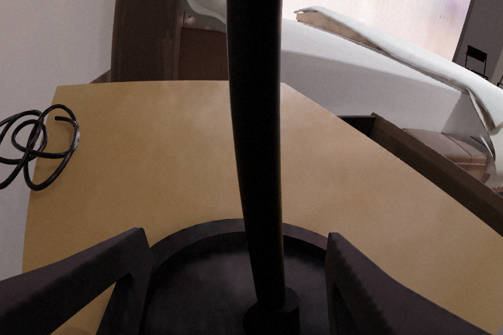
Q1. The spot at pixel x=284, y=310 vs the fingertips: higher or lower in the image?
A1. lower

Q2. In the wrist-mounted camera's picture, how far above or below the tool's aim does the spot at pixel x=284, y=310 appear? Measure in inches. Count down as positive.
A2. 1.7

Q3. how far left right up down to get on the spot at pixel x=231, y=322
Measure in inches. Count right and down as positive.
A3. -0.4, 2.4

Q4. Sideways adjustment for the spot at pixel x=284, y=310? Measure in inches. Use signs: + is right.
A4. 0.6

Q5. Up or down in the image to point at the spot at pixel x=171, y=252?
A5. down

